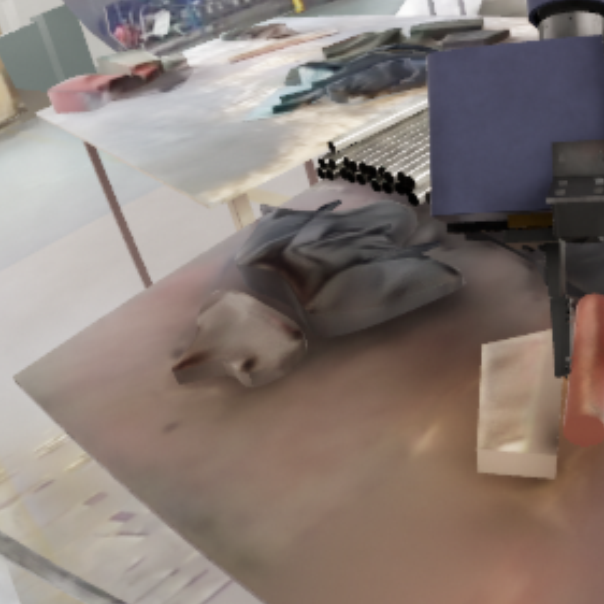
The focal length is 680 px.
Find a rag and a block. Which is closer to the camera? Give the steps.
Rag: pixel (228, 338), depth ≈ 45.0 cm
Block: pixel (536, 387), depth ≈ 32.5 cm
Depths: 32.5 < 45.0
Closer: block
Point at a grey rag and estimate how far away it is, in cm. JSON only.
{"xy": [340, 278], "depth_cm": 45.3}
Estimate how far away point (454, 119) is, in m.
0.317
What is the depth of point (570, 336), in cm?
31.0
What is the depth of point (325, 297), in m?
0.445
